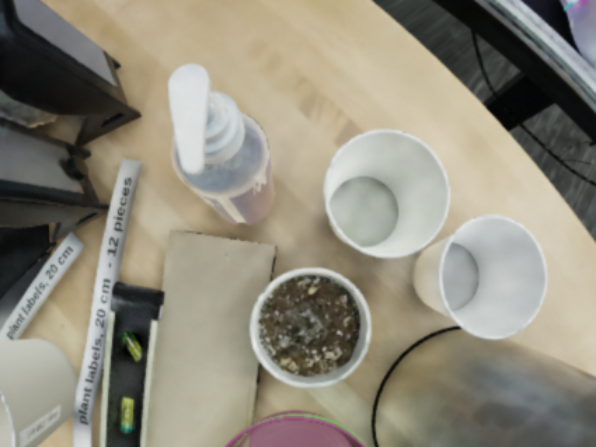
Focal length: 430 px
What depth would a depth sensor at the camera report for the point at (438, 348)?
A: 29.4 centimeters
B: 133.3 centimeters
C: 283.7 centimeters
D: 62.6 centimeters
A: 29.4 centimeters
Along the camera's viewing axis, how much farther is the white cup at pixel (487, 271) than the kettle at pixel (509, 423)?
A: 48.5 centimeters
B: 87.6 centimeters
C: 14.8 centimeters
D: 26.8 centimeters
C: 14.8 centimeters
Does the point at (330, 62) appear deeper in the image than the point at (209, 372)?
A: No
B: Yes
B: Yes
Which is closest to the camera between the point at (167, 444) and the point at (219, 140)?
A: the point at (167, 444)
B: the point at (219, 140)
B: the point at (219, 140)
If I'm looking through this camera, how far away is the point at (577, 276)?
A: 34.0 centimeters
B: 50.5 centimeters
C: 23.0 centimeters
A: 34.0 centimeters
